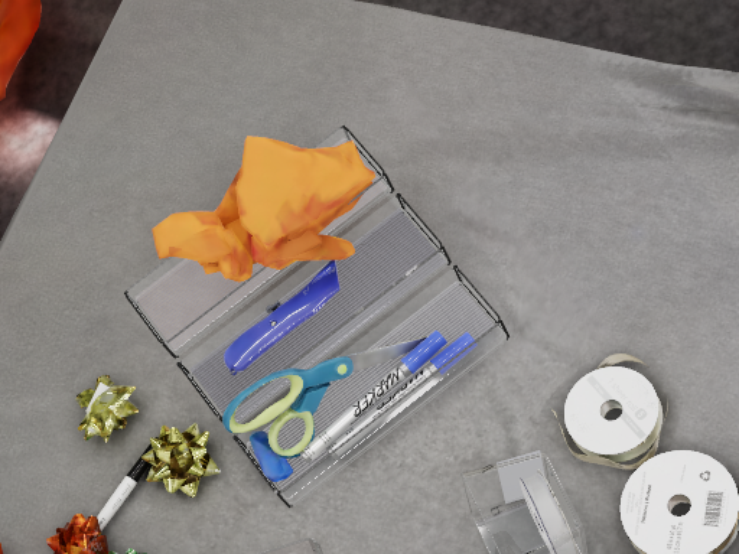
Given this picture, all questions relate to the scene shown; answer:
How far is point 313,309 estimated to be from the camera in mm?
2049

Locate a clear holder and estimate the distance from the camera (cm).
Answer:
[521,489], 187.9 cm

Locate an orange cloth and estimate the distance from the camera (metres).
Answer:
(322, 181), 2.022 metres

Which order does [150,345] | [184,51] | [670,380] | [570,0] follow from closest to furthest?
[670,380], [150,345], [184,51], [570,0]

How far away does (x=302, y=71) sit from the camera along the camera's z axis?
2234 mm

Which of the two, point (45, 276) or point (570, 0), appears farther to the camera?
point (570, 0)

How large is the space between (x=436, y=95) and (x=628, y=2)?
914 mm

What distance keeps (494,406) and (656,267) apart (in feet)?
0.630

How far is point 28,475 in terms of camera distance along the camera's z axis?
2115 millimetres

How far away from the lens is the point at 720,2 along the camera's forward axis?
117.63 inches

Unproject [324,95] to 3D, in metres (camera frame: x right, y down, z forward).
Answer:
(-0.044, -0.177, 2.214)

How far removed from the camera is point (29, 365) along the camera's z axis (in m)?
2.168

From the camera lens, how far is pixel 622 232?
2060 mm

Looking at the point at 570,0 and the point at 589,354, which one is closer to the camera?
the point at 589,354

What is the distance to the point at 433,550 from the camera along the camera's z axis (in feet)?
6.475

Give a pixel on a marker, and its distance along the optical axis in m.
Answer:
(380, 391), 2.030 m

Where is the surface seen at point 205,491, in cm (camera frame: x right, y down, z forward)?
(-14.9, 19.5, 205.9)

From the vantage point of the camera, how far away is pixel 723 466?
193.4 cm

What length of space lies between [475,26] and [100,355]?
0.482 meters

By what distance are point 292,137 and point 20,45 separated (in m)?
1.026

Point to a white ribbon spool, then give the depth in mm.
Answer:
(586, 424), 1965 mm
